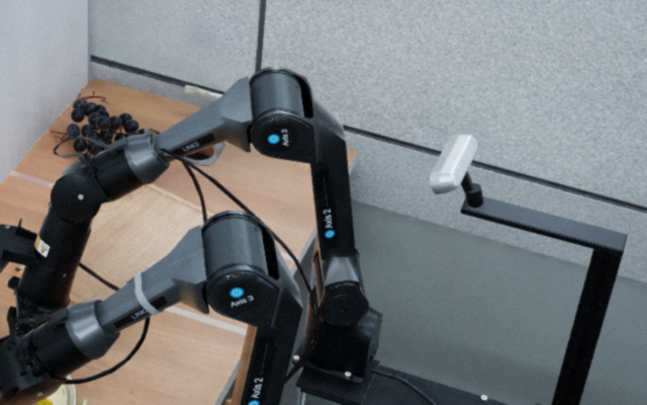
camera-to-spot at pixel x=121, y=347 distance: 1.9 meters
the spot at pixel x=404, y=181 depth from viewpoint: 2.3 meters
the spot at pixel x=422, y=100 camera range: 2.2 meters
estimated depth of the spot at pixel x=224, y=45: 2.3 meters
